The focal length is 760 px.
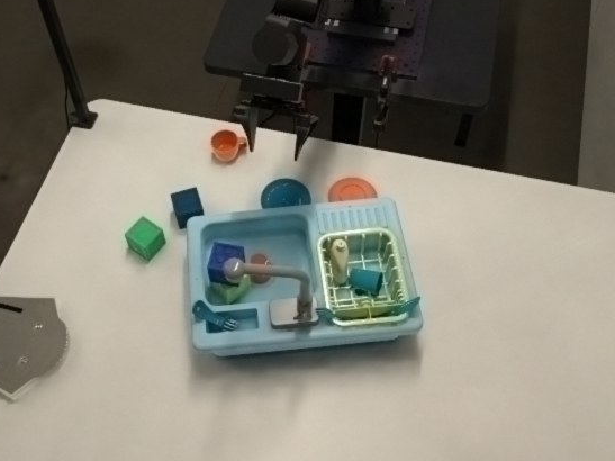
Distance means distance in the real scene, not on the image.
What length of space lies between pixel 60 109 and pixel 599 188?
1684 mm

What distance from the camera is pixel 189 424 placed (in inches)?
51.24

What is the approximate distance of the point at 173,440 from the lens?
4.223 feet

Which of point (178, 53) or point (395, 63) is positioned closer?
point (395, 63)

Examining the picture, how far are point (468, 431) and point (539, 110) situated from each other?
1474 mm

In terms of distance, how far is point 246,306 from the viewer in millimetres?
1310

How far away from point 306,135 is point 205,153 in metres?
0.44

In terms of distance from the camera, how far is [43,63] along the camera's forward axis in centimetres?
262.3

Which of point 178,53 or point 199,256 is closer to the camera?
point 199,256

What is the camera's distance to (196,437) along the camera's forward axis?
4.232ft

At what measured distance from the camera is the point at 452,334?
1.40 meters

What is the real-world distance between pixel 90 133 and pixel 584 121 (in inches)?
61.68

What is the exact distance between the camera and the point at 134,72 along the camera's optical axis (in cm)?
259.9

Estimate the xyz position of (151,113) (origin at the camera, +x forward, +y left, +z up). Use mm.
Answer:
(1659, 349, 263)

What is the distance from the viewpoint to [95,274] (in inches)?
57.00

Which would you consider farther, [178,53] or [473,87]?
[178,53]

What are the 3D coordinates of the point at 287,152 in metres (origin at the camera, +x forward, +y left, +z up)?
(1.604, 0.044, 0.166)

